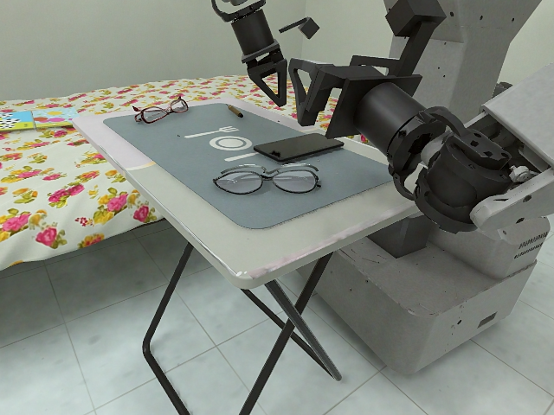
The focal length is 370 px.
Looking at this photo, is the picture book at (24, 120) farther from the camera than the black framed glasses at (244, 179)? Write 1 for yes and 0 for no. 1
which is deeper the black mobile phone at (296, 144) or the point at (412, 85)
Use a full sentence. Between the point at (412, 85) and the black mobile phone at (296, 144), the one that lies farther from the camera is the black mobile phone at (296, 144).
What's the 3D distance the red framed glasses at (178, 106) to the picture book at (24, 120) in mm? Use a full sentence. distance from the red framed glasses at (178, 106) to the picture book at (24, 120) is roughly 878 mm
